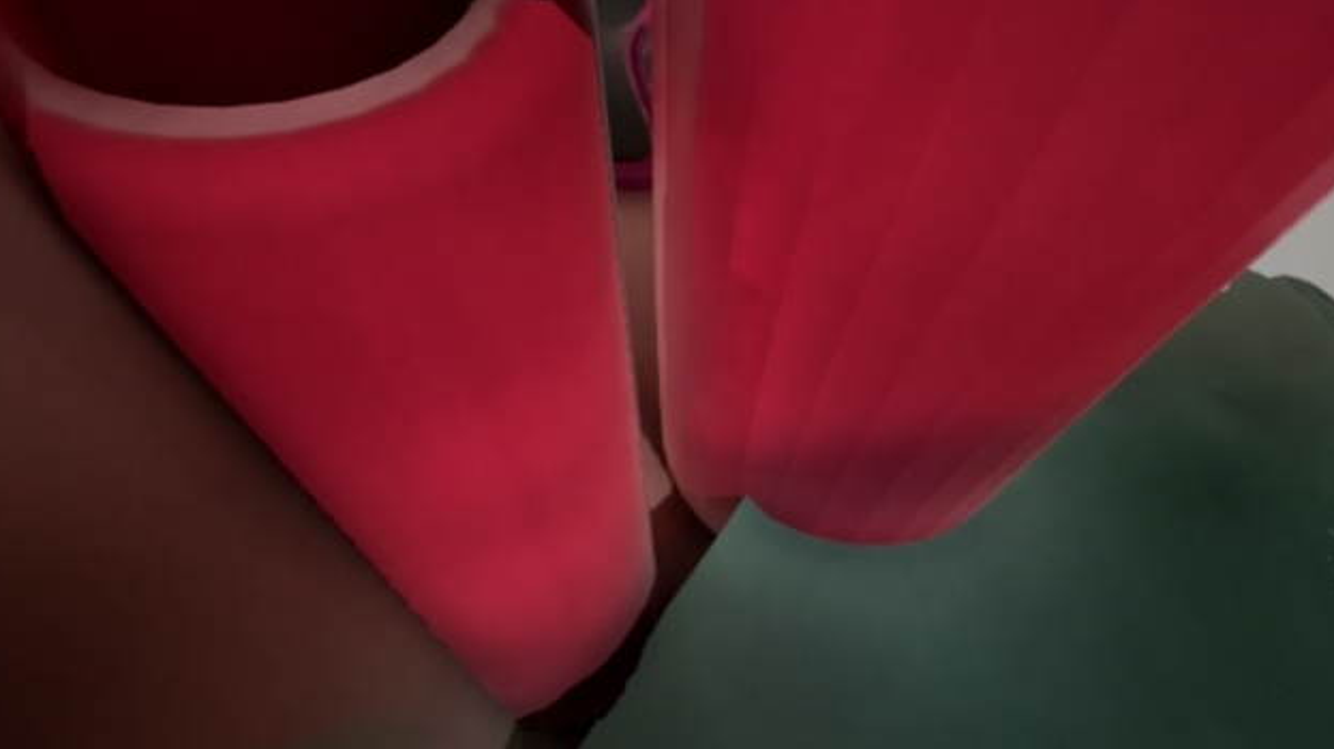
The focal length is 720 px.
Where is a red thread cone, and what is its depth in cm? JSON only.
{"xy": [275, 37], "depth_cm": 5.0}
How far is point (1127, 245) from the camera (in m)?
0.06
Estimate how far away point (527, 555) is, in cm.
6.8
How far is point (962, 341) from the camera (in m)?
0.07
